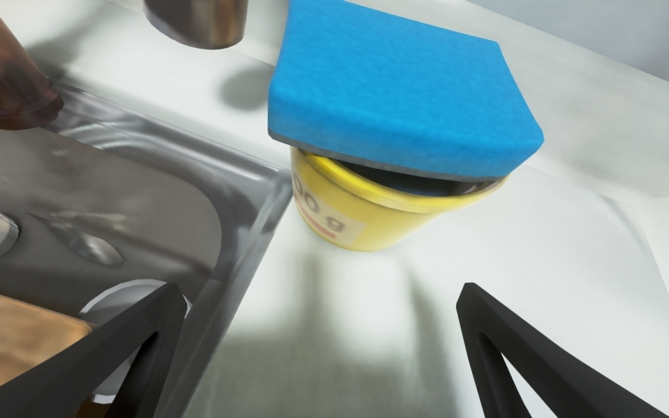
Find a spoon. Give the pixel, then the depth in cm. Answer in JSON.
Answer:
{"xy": [63, 233], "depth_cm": 29.9}

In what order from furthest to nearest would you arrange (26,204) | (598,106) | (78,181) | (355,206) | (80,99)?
(26,204) → (78,181) → (598,106) → (80,99) → (355,206)

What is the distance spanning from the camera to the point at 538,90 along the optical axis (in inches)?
8.75

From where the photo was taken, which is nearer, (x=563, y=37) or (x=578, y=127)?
(x=563, y=37)

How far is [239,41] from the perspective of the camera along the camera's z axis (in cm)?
14.0

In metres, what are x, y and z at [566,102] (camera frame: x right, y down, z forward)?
(0.189, -0.087, 0.223)

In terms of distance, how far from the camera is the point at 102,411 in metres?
0.238

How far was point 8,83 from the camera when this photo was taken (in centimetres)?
16.4

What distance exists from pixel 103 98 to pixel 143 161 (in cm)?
5.3

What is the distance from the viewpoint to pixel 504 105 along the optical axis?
0.332ft

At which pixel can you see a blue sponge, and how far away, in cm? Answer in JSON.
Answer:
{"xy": [440, 128], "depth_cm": 8.6}

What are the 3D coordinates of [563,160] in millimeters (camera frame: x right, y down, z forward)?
(215, -46, 257)

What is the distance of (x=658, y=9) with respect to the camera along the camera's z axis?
17.6cm

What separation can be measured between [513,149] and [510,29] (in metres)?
0.173

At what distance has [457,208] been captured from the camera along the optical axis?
4.19 inches

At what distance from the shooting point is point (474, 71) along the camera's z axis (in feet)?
0.360

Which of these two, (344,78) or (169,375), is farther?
(169,375)

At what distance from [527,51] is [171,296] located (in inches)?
10.89

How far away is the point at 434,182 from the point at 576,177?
0.663 ft
